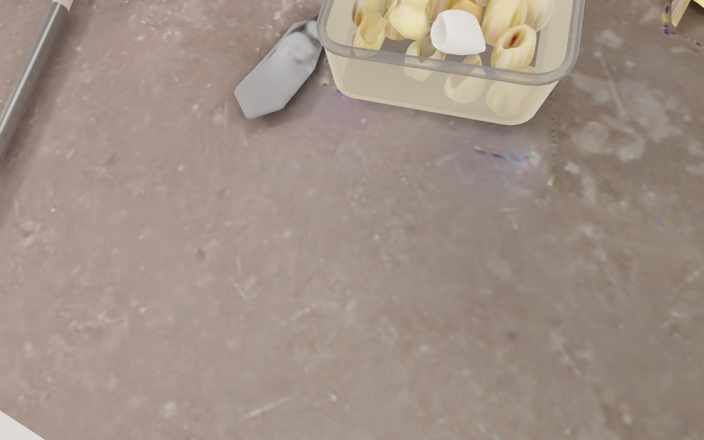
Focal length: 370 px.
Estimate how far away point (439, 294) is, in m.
0.077
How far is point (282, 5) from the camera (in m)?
0.105
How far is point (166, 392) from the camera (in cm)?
7.8
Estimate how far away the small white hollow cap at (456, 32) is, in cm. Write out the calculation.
Actual span ~ 1.1 cm
Edge pixels: (430, 32), (481, 32)
Apparent span = 481 - 430 = 51 px
Depth = focal length * actual span / apparent span = 370 * 1.1 / 51 = 8.0 cm
